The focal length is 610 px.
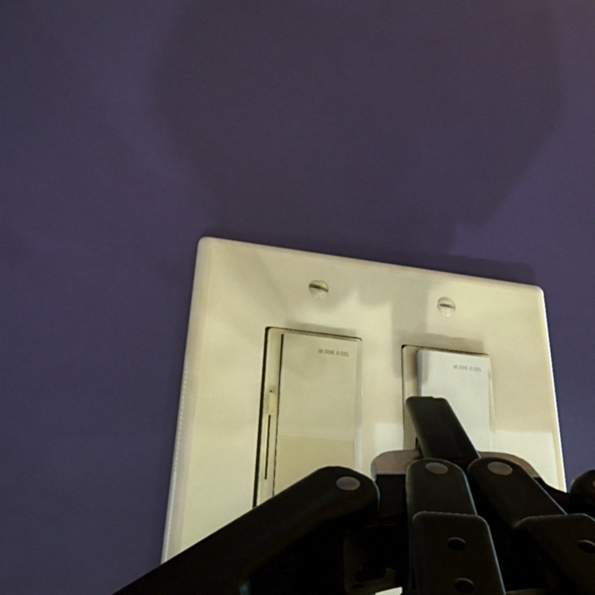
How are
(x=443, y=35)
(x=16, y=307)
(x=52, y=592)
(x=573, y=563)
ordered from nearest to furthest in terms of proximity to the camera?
(x=573, y=563) < (x=52, y=592) < (x=16, y=307) < (x=443, y=35)

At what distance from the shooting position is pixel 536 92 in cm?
27.2

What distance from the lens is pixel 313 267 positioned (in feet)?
0.662

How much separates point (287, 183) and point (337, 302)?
49 mm

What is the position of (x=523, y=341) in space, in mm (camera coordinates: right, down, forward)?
(79, 16, 212)

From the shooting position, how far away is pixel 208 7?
0.778ft

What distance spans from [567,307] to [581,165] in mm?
71

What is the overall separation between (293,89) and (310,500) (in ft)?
0.560

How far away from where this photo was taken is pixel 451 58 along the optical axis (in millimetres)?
265

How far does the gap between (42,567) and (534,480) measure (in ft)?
0.401

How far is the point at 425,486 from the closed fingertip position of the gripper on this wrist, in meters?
0.054

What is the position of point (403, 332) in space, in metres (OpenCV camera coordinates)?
(0.035, 0.011, 0.202)

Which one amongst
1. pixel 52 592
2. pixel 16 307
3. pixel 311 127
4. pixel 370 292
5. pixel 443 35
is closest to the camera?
pixel 52 592

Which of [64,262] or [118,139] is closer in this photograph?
[64,262]

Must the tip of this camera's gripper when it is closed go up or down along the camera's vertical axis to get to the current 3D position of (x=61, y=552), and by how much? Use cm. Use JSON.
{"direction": "down", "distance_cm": 3.0}

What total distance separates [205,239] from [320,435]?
7.2 cm

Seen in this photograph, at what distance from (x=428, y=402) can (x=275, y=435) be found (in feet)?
0.156

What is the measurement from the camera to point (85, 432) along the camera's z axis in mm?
170

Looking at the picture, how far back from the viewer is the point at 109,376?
0.177 metres

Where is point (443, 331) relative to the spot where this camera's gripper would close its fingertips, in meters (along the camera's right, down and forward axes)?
(0.015, -0.025, 0.039)

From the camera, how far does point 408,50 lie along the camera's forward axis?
0.851 feet

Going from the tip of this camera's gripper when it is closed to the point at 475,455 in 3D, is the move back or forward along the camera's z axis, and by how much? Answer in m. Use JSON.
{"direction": "back", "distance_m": 0.035}

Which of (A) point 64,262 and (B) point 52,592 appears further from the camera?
(A) point 64,262

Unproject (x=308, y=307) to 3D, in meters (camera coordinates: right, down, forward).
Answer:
(0.003, 0.003, 0.196)

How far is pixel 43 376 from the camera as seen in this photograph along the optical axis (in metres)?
0.172

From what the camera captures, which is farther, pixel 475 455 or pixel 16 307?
pixel 16 307

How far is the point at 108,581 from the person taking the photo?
0.519ft
